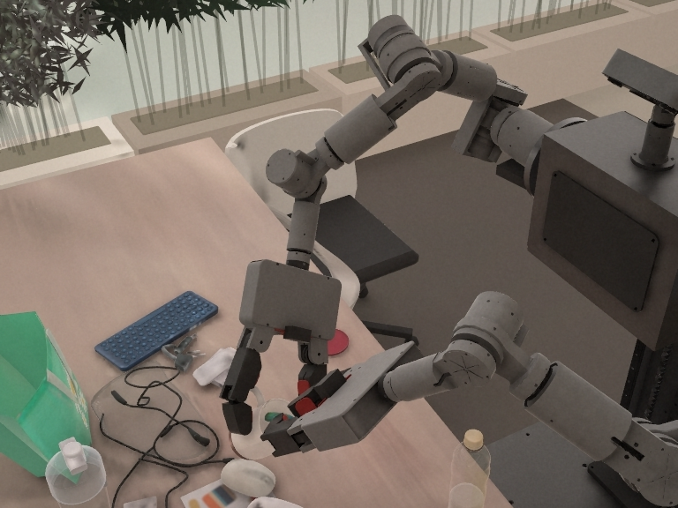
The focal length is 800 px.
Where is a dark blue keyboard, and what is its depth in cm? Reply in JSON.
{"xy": [149, 343], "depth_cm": 177.2}
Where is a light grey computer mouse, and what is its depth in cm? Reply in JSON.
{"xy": [238, 480], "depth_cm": 144.5}
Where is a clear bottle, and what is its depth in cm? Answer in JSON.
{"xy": [464, 488], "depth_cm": 130.0}
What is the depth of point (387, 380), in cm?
106.5
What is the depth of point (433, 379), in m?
0.985
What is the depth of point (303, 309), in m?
1.405
